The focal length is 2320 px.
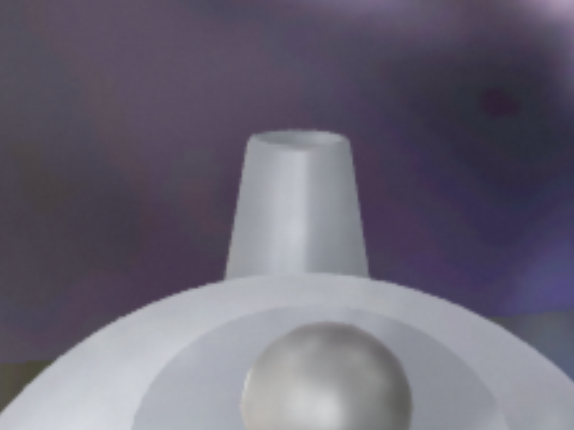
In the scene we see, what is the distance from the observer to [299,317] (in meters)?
0.334

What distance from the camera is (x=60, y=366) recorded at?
0.349 meters

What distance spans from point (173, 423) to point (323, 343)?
0.096 feet

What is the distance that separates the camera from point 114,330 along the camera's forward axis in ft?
1.146

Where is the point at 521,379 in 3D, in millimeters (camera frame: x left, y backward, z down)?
(-34, -338, 24)

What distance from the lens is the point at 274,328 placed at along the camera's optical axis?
0.332m

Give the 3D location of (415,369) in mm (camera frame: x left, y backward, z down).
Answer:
(-18, -328, 22)

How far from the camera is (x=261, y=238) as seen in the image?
36.3 centimetres

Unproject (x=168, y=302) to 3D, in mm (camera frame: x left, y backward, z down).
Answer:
(18, -352, 13)

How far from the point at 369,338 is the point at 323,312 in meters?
0.029

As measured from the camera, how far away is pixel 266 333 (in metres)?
0.331

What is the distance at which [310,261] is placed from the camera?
36.2 centimetres

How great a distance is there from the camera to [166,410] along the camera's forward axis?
0.322 metres

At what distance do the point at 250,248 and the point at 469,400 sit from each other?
0.178 feet

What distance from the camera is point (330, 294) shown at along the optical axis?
1.132 feet

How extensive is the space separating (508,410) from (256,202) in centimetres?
5.8

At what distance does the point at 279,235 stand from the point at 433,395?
48mm
